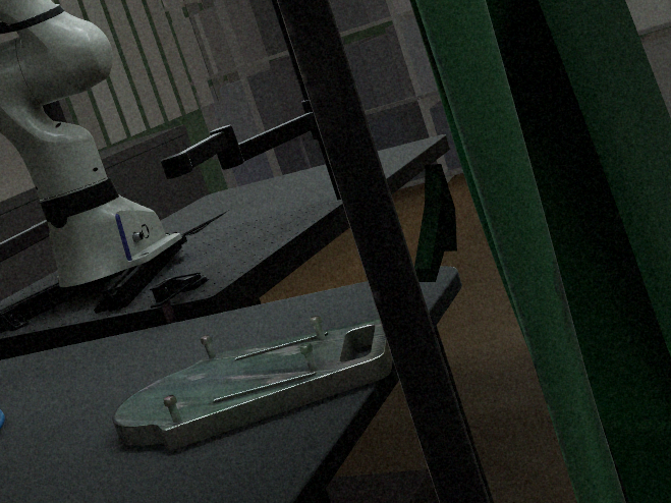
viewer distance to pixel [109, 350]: 1.41 m
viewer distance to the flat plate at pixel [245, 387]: 1.00 m
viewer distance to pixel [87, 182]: 1.63 m
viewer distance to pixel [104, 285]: 1.78 m
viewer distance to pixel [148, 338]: 1.40 m
